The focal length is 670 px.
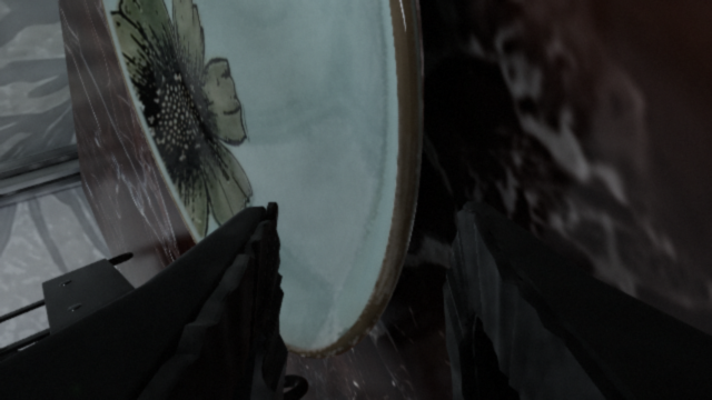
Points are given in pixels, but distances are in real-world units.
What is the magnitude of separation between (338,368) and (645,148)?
160 millimetres

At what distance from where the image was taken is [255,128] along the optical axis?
0.206 m

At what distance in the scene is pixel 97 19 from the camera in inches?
15.25

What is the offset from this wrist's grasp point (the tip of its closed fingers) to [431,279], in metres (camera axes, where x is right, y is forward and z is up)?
(0.017, 0.072, -0.013)

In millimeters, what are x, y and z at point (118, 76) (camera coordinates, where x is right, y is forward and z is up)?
(-137, 388, 72)

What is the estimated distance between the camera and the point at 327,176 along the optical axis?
6.80 inches

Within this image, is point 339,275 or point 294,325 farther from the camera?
point 294,325

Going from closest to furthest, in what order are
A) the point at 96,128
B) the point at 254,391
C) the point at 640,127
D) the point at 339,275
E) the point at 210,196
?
the point at 254,391
the point at 640,127
the point at 339,275
the point at 210,196
the point at 96,128

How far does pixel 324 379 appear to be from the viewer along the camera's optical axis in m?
0.253

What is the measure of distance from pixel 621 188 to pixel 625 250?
0.011 meters

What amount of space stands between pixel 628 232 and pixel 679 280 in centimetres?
1.1

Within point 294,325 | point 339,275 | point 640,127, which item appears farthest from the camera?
point 294,325

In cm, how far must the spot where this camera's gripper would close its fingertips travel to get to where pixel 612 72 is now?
4.6

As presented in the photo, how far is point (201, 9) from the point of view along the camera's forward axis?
21.4cm

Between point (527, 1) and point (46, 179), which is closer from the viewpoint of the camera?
point (527, 1)

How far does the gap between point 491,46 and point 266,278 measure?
0.216ft

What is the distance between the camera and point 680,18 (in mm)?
89

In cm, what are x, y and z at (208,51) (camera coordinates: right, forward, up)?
(-4.8, 22.0, 4.9)

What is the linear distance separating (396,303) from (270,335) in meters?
0.103

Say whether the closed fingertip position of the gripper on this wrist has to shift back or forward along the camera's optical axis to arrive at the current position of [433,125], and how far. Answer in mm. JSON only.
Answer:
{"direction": "forward", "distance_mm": 51}

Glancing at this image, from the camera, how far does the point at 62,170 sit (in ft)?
2.289

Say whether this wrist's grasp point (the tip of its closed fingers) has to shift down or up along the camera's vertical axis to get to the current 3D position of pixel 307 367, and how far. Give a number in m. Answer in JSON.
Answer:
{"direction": "down", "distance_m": 0.059}

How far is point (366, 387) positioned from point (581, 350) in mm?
184

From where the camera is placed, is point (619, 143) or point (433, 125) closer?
point (619, 143)

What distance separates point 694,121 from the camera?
0.302 feet

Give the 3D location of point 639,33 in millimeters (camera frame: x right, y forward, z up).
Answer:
(40, 95, 24)

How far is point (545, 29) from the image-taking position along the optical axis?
10.9 cm
